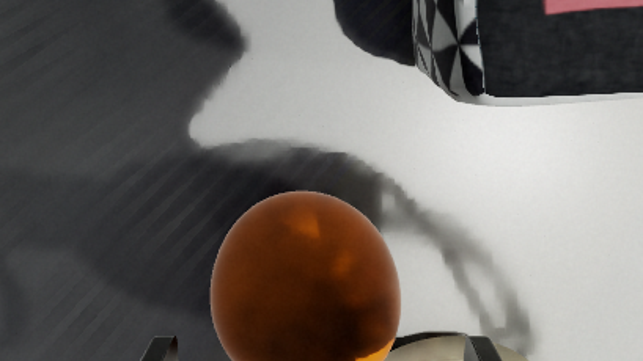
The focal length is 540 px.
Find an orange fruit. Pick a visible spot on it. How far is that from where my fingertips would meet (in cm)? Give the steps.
Where the fingertips would meet: pixel (322, 340), depth ~ 17.8 cm
Orange fruit: pixel (279, 273), depth ~ 16.9 cm
Ahead = object depth - fingertip depth = 16.9 - 17.8 = -0.9 cm
Right of the fingertips ~ -1.3 cm
Down from the fingertips ~ -2.4 cm
Straight-line distance = sqrt(ahead**2 + right**2 + down**2) = sqrt((-0.9)**2 + (-1.3)**2 + (-2.4)**2) = 2.9 cm
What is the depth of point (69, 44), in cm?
21.7
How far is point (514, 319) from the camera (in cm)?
24.1
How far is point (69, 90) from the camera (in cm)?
22.0
